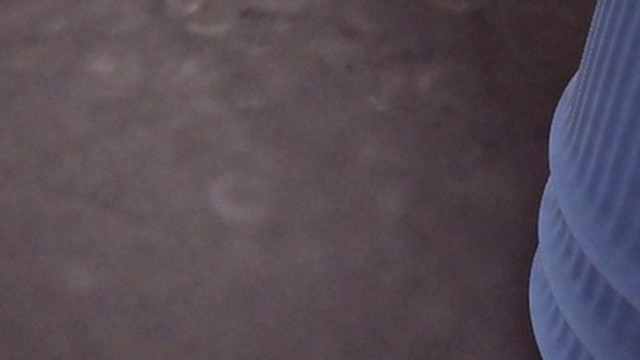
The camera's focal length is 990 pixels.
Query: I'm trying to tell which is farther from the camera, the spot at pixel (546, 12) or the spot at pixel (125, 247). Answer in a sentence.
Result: The spot at pixel (546, 12) sits farther back.
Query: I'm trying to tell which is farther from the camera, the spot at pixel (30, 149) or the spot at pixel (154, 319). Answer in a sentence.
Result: The spot at pixel (30, 149) sits farther back.
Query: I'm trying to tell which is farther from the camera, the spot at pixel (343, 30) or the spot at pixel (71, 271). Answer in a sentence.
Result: The spot at pixel (343, 30) sits farther back.
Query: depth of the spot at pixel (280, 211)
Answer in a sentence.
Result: The camera is 21.7cm from the spot at pixel (280, 211).
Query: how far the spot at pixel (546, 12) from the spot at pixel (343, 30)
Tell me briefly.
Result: Roughly 5.1cm.
